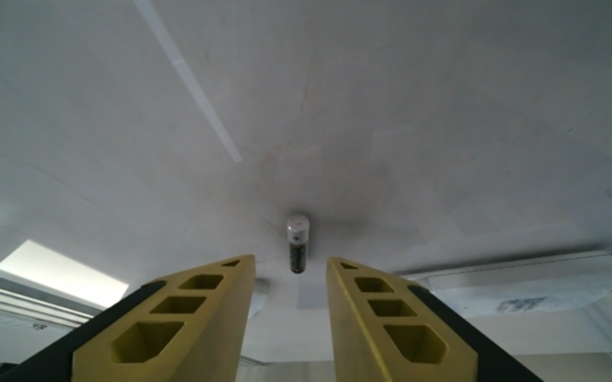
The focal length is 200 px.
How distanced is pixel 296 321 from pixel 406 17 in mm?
258

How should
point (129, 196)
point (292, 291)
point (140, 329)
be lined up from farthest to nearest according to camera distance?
point (292, 291) → point (129, 196) → point (140, 329)

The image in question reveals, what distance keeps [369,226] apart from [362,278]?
0.037 meters

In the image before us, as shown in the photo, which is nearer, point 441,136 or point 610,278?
point 441,136

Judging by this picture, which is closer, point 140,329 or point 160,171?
point 140,329

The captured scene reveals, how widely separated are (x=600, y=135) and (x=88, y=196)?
0.198 m

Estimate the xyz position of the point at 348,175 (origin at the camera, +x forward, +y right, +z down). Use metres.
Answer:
(0.079, 0.017, -0.006)

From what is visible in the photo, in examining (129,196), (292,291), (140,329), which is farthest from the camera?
(292,291)

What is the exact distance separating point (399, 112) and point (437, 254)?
0.099 m

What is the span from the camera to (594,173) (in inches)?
3.04

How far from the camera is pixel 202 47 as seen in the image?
51 mm

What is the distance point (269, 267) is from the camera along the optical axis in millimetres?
133

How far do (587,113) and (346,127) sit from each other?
74mm

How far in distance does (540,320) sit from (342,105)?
0.328 metres

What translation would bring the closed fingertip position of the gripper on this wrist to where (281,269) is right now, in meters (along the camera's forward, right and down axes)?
(0.040, -0.009, 0.020)

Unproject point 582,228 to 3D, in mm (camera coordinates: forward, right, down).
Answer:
(101, 141, 19)

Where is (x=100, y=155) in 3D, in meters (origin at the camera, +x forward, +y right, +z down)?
(0.073, -0.076, -0.013)

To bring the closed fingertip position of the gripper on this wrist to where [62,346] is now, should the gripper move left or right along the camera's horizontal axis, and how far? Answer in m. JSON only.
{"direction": "left", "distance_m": 0.038}

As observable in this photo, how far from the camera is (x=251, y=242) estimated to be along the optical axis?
112 mm

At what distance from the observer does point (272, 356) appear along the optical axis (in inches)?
15.73

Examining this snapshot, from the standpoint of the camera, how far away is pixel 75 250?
0.120m

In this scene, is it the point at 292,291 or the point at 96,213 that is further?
the point at 292,291

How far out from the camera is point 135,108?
0.061m

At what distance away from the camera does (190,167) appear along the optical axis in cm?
7.7

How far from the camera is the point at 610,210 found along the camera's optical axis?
0.300ft

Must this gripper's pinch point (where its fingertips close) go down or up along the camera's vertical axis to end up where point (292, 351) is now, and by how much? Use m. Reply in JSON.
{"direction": "down", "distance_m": 0.254}

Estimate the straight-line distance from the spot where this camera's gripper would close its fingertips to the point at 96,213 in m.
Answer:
0.097
